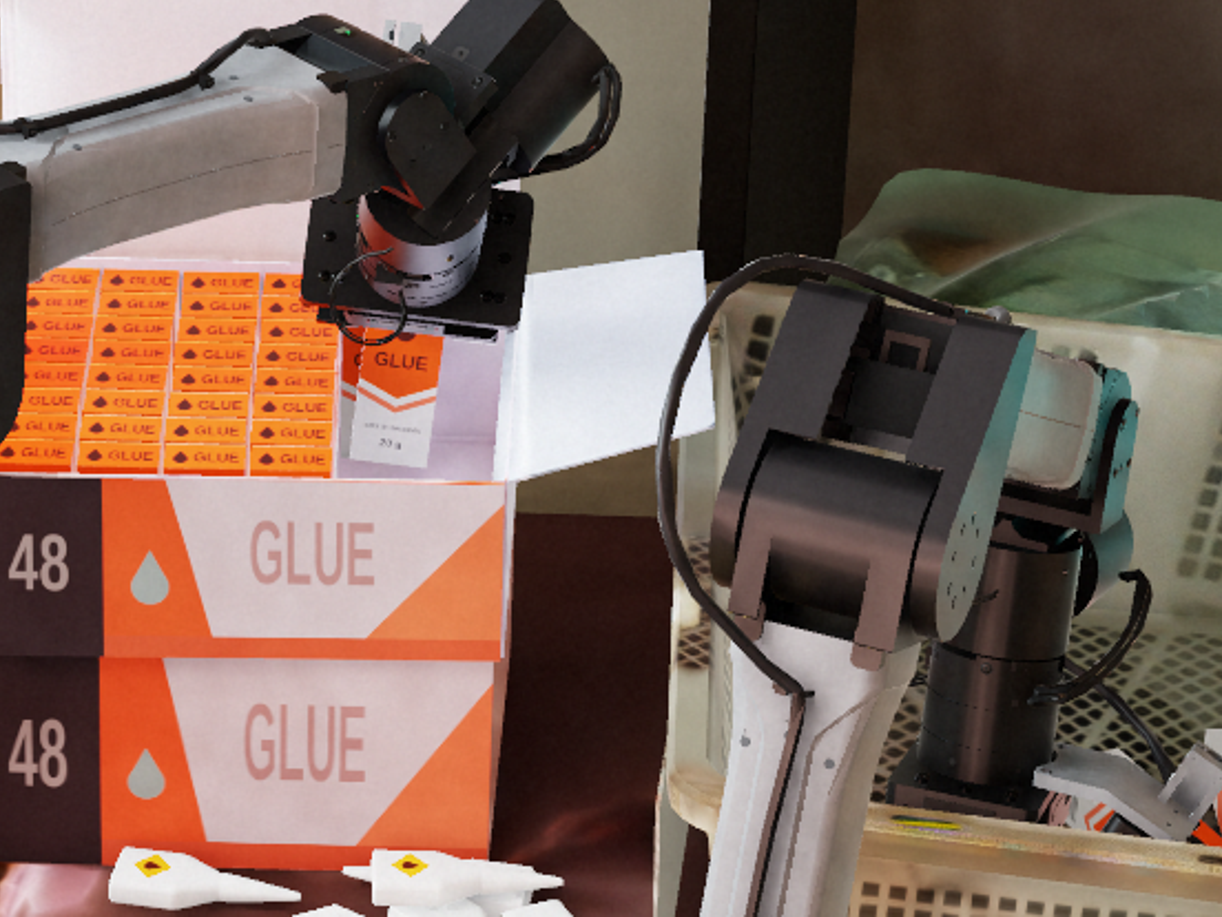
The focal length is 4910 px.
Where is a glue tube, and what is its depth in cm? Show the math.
Location: (167, 891)
Opposite edges: (113, 873), (301, 897)
Span in the image = √((301 − 113)² + (897 − 873)²) = 190 px
Physical span ≈ 8.8 cm
Distance from the camera = focal length × physical span / span in the image = 4910 × 8.8 / 190 = 227.4 cm
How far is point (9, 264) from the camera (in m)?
1.97
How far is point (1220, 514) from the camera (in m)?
2.48
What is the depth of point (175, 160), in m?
2.03
